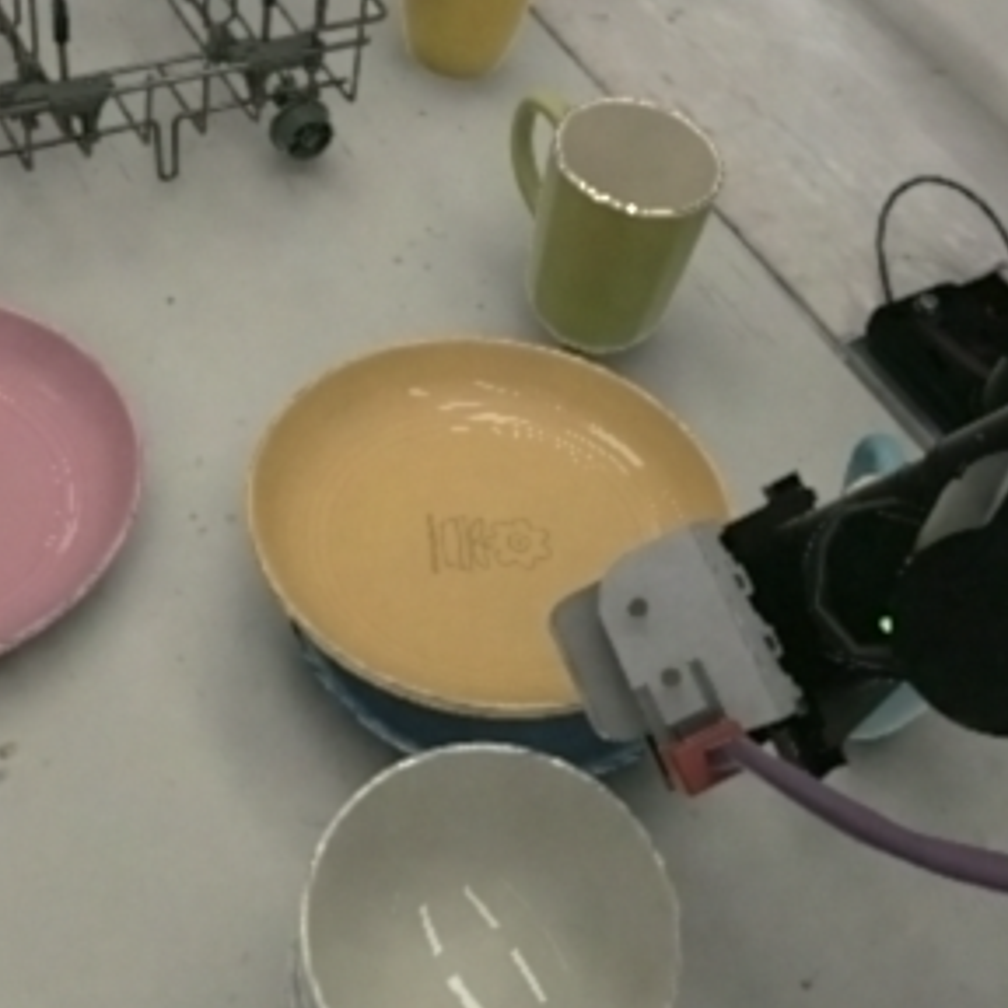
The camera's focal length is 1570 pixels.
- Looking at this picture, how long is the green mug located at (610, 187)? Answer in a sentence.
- That's around 12.4cm.
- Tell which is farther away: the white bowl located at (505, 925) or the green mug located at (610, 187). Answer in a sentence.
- That would be the green mug.
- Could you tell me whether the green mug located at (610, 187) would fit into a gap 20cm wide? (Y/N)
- Y.
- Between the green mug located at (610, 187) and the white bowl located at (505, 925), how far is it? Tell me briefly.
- roughly 39.8cm
